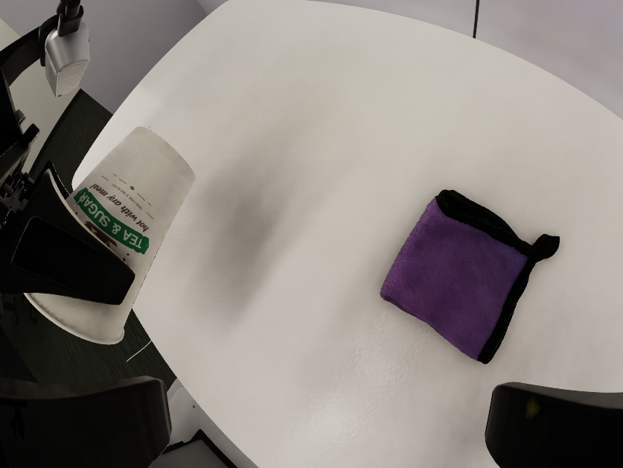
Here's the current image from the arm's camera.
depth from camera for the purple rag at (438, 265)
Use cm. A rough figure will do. approx. 21 centimetres
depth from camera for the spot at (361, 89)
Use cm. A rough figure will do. approx. 31 centimetres
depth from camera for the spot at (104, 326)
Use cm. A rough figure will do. approx. 13 centimetres
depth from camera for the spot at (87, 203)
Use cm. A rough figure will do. approx. 12 centimetres
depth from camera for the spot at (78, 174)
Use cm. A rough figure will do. approx. 50 centimetres
